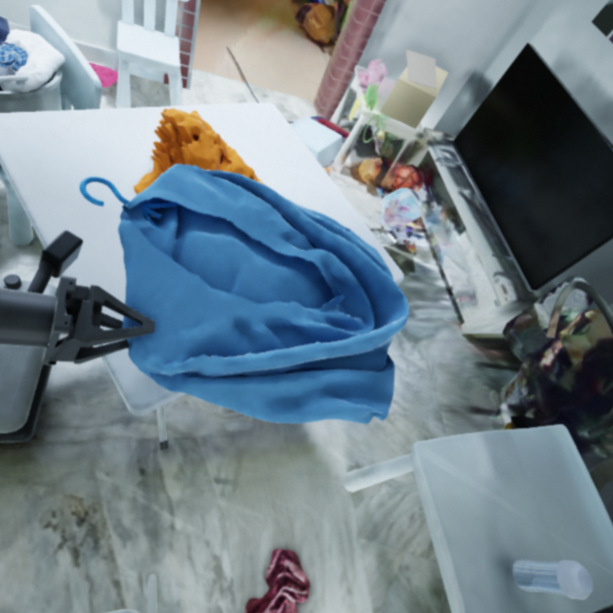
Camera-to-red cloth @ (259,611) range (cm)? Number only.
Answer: 118.6
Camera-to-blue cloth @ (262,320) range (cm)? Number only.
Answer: 60.7
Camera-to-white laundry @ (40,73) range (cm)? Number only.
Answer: 117.7
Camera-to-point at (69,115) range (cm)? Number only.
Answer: 96.8
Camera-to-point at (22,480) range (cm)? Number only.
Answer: 117.2
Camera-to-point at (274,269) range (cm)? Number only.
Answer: 66.9
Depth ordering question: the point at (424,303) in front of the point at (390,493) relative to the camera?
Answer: Nope.
